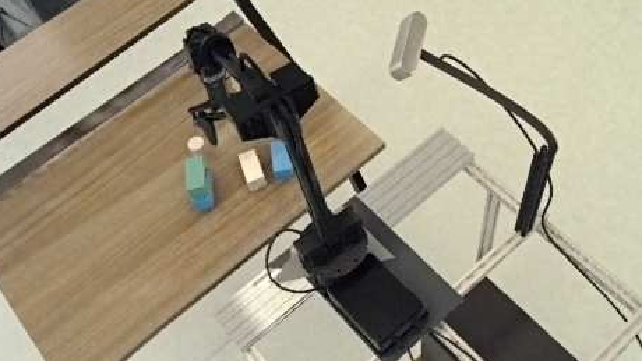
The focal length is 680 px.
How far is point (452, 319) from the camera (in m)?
1.257
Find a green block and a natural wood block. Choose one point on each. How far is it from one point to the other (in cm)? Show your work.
Green block: pixel (194, 181), depth ≈ 110.0 cm
Natural wood block: pixel (247, 165), depth ≈ 114.1 cm
Difference across the image ≈ 8.6 cm
Depth difference = 114.1 - 110.0 = 4.1 cm
Straight-line distance = sqrt(difference across the image^2 + depth difference^2) = sqrt(8.6^2 + 4.1^2) = 9.5 cm
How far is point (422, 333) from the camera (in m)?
0.997
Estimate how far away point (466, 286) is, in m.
1.031
